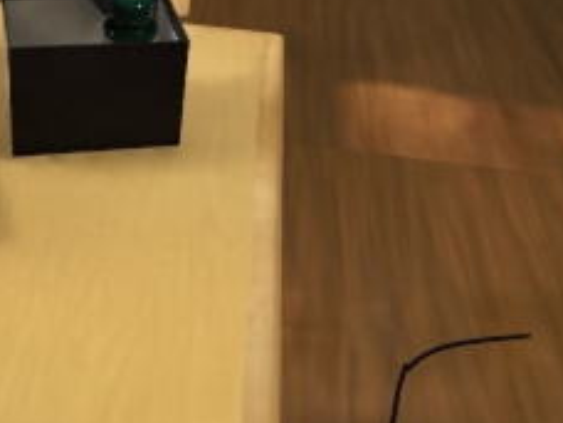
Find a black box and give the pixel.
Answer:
(114, 107)

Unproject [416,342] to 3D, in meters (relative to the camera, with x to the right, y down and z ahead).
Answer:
(0.248, 0.247, 1.692)

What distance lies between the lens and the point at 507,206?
2.080 metres

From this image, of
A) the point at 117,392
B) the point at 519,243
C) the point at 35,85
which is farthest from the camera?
the point at 519,243

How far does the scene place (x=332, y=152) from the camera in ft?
7.067

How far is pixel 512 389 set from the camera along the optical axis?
5.386 feet

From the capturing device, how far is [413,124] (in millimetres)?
2308

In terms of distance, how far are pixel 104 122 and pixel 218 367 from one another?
255 mm

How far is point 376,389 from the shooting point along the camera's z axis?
158.7 cm

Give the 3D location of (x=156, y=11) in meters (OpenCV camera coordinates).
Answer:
(-0.120, -0.192, 0.786)

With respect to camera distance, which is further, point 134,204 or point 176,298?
point 134,204

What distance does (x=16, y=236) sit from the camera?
2.063 ft

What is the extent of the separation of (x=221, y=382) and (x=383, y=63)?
82.93 inches

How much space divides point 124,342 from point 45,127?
0.736ft

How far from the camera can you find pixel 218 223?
0.677 meters

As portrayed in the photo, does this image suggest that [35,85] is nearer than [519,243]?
Yes

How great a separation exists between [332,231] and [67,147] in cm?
123.8

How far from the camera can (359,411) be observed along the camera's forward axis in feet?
5.057
